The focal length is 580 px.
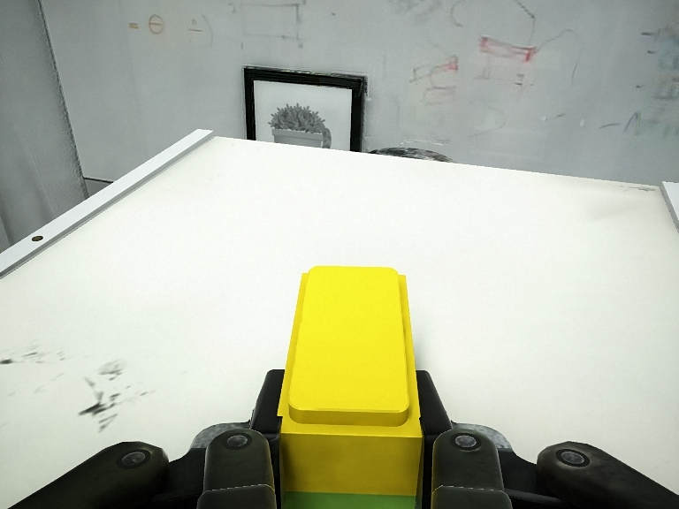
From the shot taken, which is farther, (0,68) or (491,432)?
(0,68)

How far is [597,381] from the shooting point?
0.195 metres

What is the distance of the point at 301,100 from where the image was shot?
122.8 centimetres

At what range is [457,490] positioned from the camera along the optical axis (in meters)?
0.090

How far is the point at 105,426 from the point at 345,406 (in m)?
0.091

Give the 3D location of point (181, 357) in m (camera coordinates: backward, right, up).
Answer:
(-0.205, -0.056, -0.036)

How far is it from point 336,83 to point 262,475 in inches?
45.40

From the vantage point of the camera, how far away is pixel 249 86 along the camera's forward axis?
1.247m

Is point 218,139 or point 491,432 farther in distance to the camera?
point 218,139

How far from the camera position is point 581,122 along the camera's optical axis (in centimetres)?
109.3

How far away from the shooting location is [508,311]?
22.9 centimetres

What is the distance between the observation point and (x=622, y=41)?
1008 mm

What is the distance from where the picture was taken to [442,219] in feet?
0.980

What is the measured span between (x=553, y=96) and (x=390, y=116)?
1.041 feet

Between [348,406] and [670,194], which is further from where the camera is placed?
[670,194]

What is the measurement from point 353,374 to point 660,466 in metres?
0.099

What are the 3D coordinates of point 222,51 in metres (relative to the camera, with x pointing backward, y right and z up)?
(-1.248, -0.251, 0.435)
